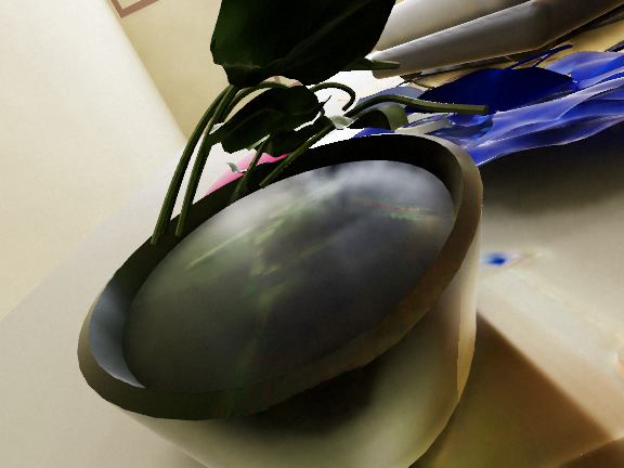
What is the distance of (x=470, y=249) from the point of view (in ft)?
0.291

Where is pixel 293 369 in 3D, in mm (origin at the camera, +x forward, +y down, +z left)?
(91, 43, 6)

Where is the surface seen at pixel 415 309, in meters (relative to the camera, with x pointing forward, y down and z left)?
(0.075, 0.019, -0.026)

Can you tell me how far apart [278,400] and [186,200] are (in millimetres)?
132

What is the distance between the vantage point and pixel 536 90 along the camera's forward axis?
281 millimetres

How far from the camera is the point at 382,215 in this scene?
147 mm

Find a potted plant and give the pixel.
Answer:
[348,264]

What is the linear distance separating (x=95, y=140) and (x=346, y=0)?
1.293 meters

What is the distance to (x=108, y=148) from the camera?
1102 millimetres

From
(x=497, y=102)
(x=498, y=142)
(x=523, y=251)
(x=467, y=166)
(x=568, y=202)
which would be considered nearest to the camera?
(x=467, y=166)

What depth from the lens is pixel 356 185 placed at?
18.8 centimetres

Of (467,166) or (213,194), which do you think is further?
(213,194)

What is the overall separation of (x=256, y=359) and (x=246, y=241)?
0.092 meters

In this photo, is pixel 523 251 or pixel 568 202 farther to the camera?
pixel 568 202

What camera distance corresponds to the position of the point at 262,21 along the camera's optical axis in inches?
3.22

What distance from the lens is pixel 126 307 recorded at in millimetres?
161

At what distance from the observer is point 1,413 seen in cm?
26.5

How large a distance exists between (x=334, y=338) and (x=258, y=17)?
9.9 cm
